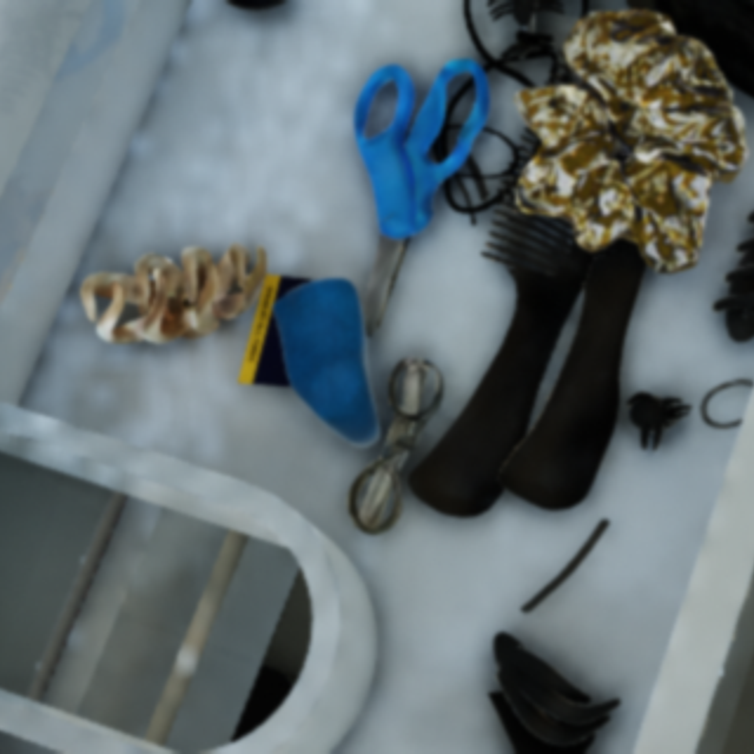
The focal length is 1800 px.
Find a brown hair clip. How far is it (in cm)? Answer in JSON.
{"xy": [173, 316], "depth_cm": 79.0}
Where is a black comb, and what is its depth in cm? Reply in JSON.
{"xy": [561, 441], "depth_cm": 76.1}
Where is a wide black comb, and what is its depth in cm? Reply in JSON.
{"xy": [467, 444], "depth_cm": 76.7}
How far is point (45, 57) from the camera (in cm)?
61.8
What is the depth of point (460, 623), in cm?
75.2
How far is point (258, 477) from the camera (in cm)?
77.6
